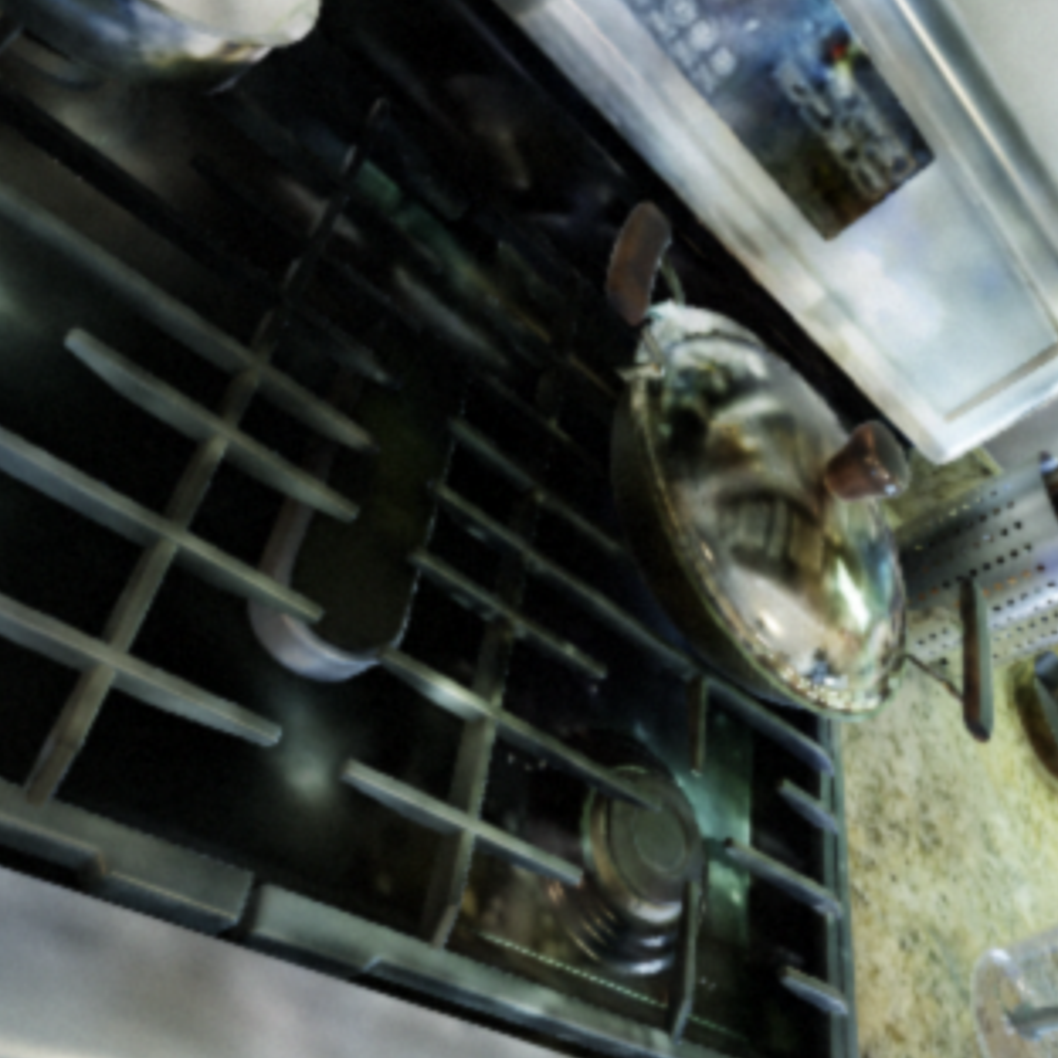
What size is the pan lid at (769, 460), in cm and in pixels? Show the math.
Real size ~ 27.1 cm
Edges: (694, 308), (888, 697)
Size in the image = sqrt((888 - 694)**2 + (697 - 308)**2) = 435 px
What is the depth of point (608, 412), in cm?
64.1
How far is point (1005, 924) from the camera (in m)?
0.837
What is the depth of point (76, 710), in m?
0.328
